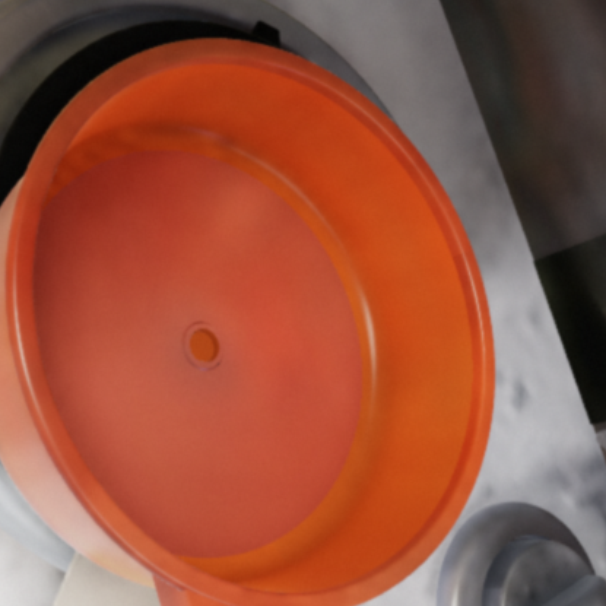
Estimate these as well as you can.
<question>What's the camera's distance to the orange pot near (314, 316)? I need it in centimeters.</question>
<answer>20.6 cm</answer>
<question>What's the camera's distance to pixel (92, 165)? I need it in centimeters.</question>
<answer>18.5 cm</answer>
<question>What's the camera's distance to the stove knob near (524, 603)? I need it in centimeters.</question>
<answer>25.3 cm</answer>
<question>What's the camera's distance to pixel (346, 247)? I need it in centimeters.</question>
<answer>21.3 cm</answer>
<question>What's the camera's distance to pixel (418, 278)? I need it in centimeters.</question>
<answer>20.5 cm</answer>
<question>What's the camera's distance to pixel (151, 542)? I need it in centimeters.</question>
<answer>14.6 cm</answer>
